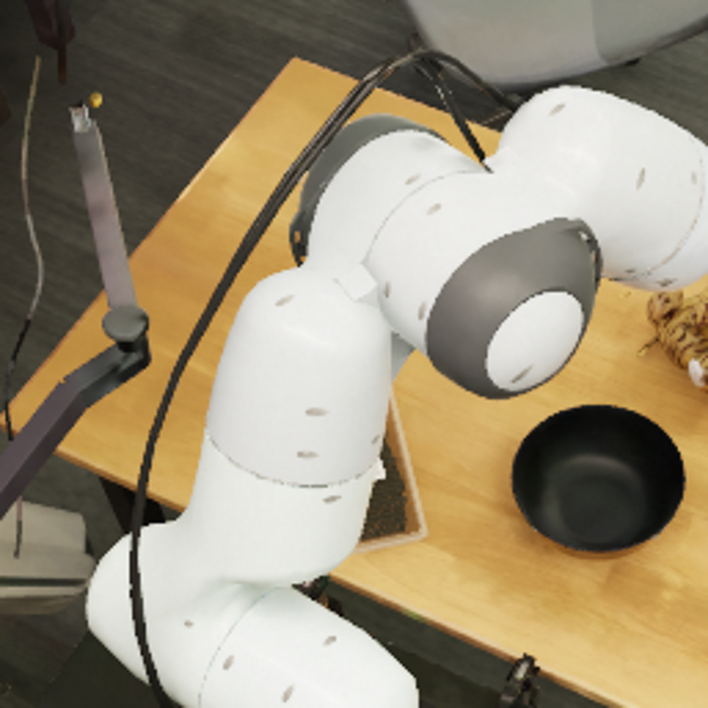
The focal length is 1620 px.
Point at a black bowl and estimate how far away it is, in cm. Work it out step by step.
Position in the image: (618, 488)
Endpoints: (539, 537), (655, 421)
Span in pixels = √((655 - 539)² + (537 - 421)²) = 164 px
True span ≈ 16.3 cm
Distance from the camera = focal length · true span / span in pixels = 1620 · 16.3 / 164 = 161.0 cm
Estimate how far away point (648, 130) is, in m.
1.007
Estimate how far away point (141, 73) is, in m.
3.004
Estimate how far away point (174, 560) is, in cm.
105.6
